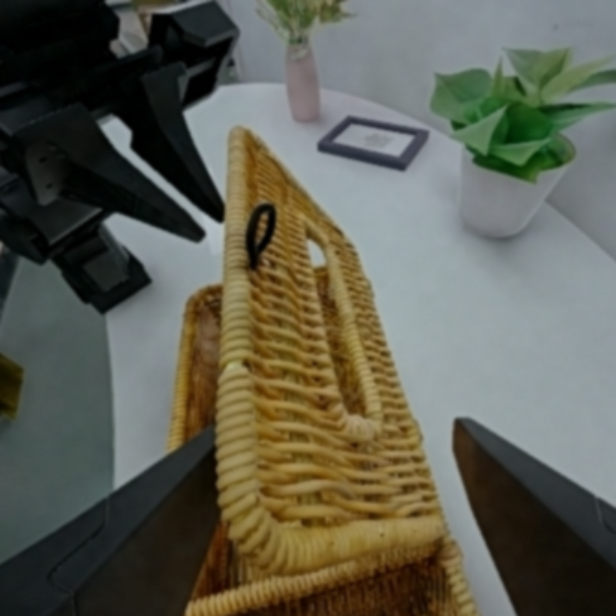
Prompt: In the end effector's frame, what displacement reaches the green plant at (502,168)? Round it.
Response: right 0.15 m, then up 0.10 m, then forward 0.23 m

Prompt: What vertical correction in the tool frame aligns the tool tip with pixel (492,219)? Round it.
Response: up 0.05 m

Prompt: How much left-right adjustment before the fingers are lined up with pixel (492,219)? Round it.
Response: right 0.18 m

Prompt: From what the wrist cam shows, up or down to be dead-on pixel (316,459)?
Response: down

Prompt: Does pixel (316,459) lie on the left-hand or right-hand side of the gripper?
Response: left

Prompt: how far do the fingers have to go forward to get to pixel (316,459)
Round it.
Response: approx. 0.14 m

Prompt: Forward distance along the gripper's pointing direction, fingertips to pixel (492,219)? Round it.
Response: approx. 0.30 m

